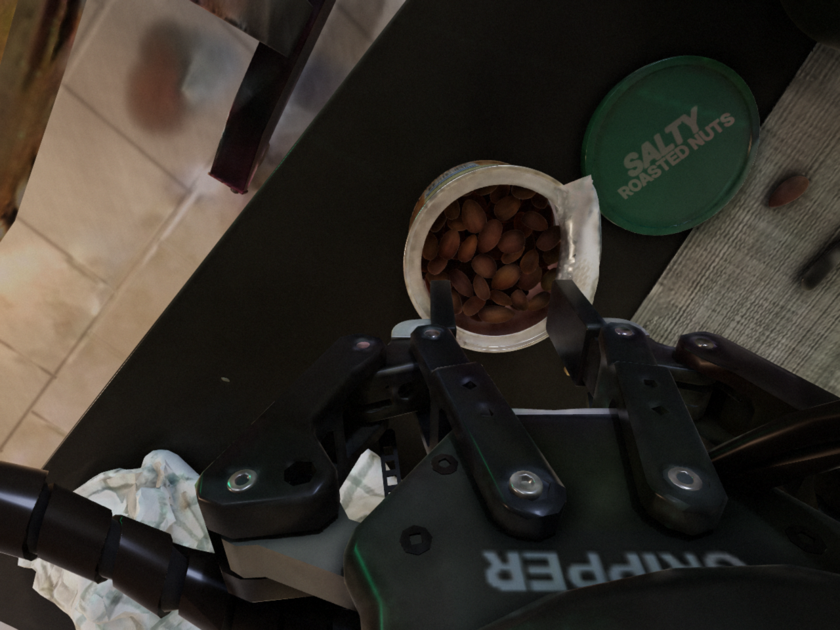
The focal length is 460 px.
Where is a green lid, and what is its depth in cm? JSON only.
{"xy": [664, 180], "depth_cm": 24.2}
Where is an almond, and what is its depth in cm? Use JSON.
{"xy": [493, 226], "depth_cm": 21.8}
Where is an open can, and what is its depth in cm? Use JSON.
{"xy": [579, 249], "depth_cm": 19.8}
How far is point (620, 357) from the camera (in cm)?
11.3
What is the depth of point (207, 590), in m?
0.092
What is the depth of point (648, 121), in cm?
23.2
